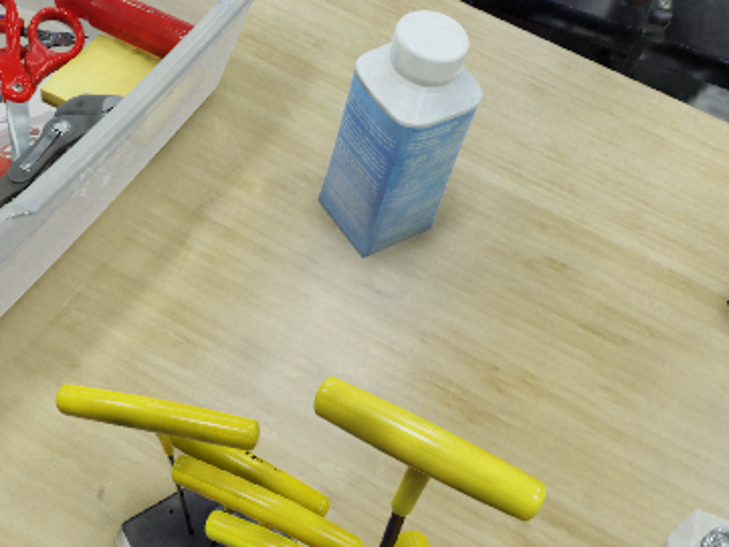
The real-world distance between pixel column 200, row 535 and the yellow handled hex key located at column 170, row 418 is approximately 145 mm.
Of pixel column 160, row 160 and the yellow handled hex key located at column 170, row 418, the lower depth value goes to the yellow handled hex key located at column 170, row 418.
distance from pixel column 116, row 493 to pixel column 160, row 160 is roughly 224 mm
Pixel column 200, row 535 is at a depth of 533 mm.
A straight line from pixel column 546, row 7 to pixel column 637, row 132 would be 162 mm long.
